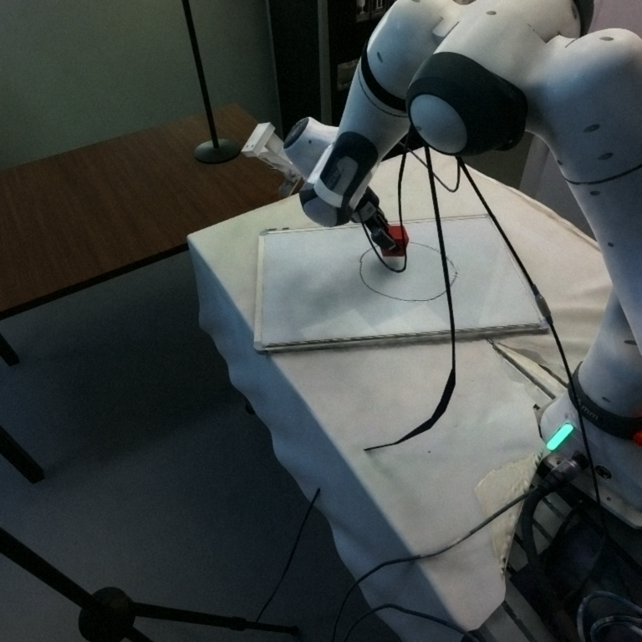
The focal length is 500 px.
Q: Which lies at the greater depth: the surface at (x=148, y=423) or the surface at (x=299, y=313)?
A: the surface at (x=148, y=423)
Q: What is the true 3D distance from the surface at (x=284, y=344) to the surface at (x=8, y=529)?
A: 121.0 cm
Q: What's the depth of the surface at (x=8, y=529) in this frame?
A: 155.6 cm
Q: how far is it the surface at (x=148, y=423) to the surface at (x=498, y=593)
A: 140.6 cm
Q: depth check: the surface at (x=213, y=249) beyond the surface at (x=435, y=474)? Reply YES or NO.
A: YES
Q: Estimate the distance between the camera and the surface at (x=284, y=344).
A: 100.1 cm
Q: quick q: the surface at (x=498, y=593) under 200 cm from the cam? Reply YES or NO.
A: YES
